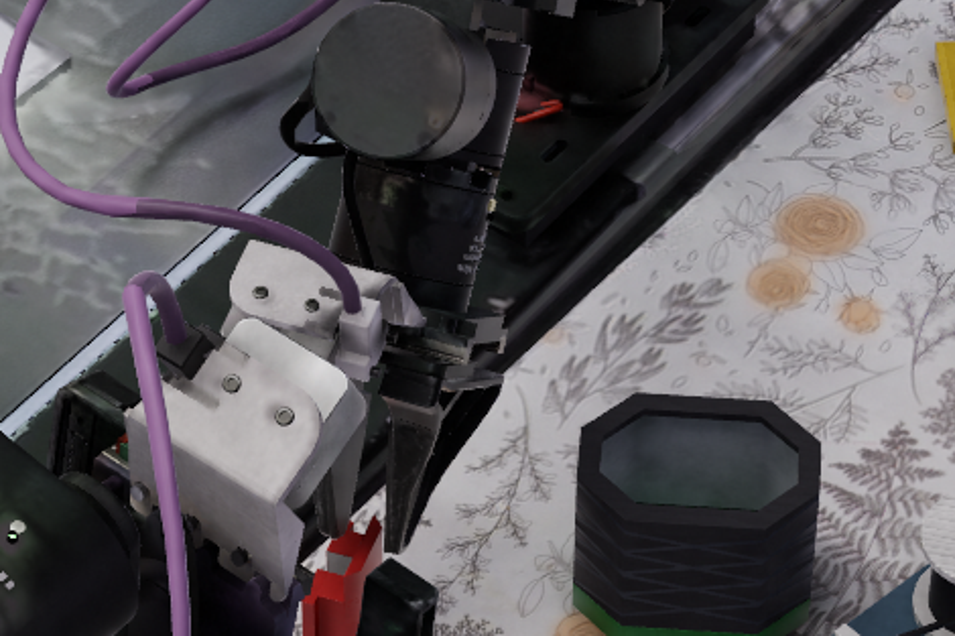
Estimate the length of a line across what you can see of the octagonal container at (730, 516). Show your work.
True size: about 9.5 cm
Edge pixels: (575, 512), (816, 519)
Apparent size = sqrt((816 - 575)^2 + (519 - 512)^2) = 241 px
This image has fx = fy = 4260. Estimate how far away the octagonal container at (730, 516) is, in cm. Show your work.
Distance from the camera = focal length * true size / apparent size = 4260 * 9.5 / 241 = 167.9 cm
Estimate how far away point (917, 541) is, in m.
1.761
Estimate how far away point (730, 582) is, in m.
1.682
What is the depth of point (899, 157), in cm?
192.2
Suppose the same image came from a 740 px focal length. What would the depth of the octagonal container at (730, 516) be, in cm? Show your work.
Distance from the camera = focal length * true size / apparent size = 740 * 9.5 / 241 = 29.2 cm
